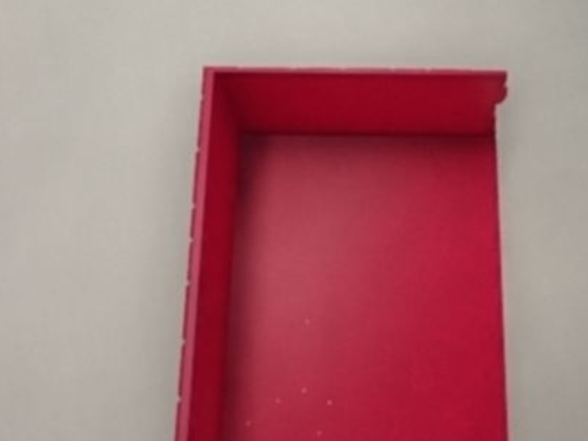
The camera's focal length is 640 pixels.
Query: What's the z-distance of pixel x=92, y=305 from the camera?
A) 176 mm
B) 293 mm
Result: A)
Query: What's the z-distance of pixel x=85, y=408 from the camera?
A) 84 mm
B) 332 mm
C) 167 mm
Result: C)
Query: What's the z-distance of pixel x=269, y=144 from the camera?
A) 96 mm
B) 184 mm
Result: B)
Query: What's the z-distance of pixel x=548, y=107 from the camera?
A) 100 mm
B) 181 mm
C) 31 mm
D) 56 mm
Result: B)
